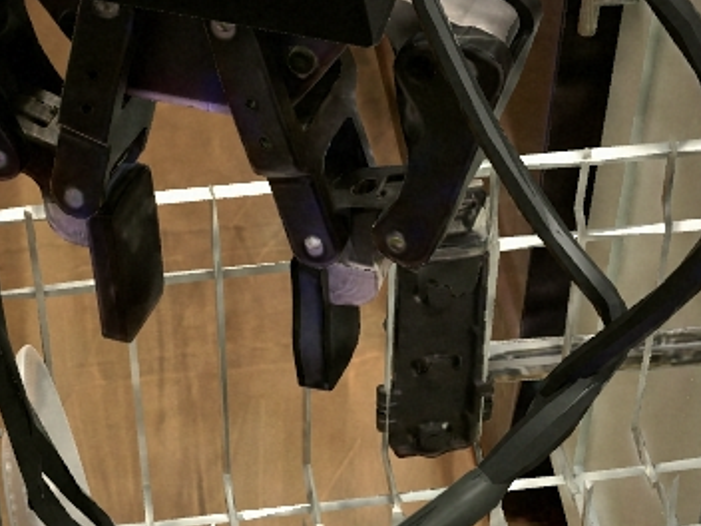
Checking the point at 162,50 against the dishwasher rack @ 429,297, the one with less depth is the point at 162,50.
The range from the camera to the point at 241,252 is two hundred eight centimetres.
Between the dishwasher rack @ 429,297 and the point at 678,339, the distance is fifteen centimetres.
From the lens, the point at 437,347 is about one hundred ten centimetres away.
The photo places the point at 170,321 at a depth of two hundred one centimetres.
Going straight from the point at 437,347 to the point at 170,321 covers ninety-three centimetres.
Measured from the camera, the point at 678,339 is one hundred fifteen centimetres away.
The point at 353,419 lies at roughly one hundred ninety-four centimetres from the camera.
